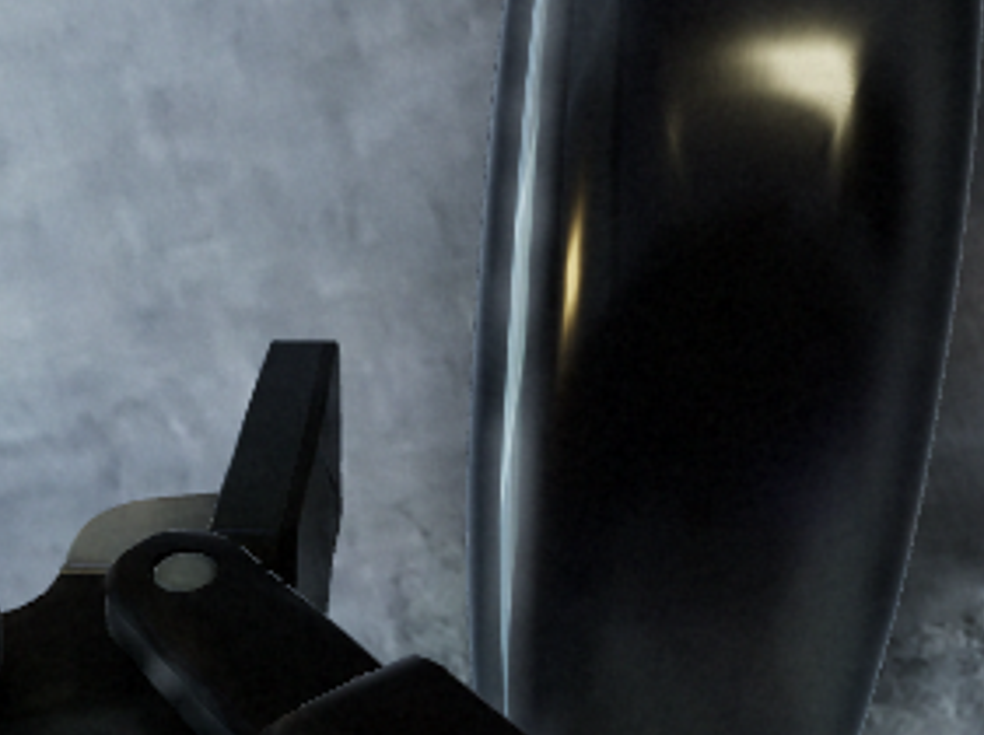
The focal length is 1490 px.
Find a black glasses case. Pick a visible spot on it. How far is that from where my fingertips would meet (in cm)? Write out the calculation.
Where the fingertips would meet: at (727, 383), depth ≈ 16.7 cm
Black glasses case: at (719, 547), depth ≈ 20.1 cm
Forward = object depth - fingertip depth = 20.1 - 16.7 = 3.4 cm
Right of the fingertips ≈ 0.6 cm
Down from the fingertips ≈ 2.8 cm
Straight-line distance = √(forward² + right² + down²) = √(3.4² + 0.6² + 2.8²) = 4.4 cm
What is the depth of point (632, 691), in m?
0.211
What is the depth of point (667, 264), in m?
0.188
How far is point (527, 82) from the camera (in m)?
0.187
